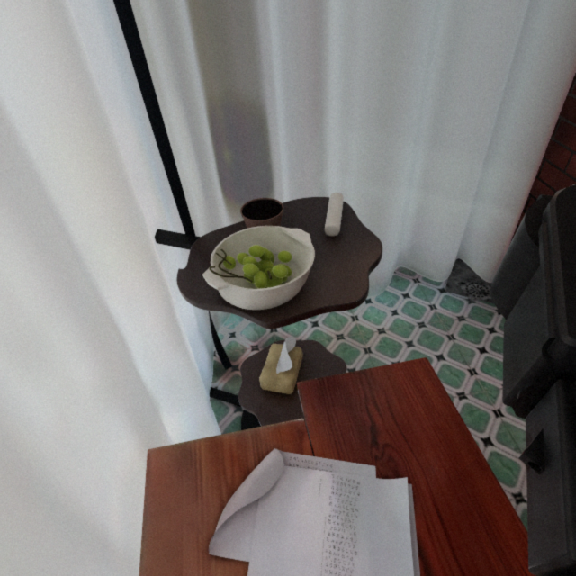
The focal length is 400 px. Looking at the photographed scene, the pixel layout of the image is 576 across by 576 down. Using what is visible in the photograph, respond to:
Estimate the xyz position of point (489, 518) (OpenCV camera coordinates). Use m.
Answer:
(0.268, 0.308, 0.534)

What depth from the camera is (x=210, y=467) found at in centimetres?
60.8

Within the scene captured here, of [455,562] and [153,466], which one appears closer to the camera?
[455,562]

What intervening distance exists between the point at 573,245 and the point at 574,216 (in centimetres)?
3.2

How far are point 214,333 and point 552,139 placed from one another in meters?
1.21

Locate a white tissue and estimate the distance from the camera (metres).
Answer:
[292,341], 1.065 metres

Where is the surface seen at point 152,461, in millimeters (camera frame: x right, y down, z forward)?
(-210, 268, 620)

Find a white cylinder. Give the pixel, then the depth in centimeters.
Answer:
[337,200], 84.6 centimeters

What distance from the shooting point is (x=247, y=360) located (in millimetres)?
1140

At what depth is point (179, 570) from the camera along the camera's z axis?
51.2cm

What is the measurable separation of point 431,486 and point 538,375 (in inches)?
15.00

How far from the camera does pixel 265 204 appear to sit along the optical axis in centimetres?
79.0

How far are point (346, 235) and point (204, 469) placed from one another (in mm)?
489

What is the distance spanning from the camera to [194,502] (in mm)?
572

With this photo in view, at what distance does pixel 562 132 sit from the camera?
1224 mm

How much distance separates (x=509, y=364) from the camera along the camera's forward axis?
30.6cm

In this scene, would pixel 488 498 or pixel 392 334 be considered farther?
pixel 392 334

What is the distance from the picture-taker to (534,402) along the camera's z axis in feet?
0.92

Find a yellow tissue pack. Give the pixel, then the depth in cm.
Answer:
(285,384), 102.0 cm

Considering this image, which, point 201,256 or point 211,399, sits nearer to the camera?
point 201,256
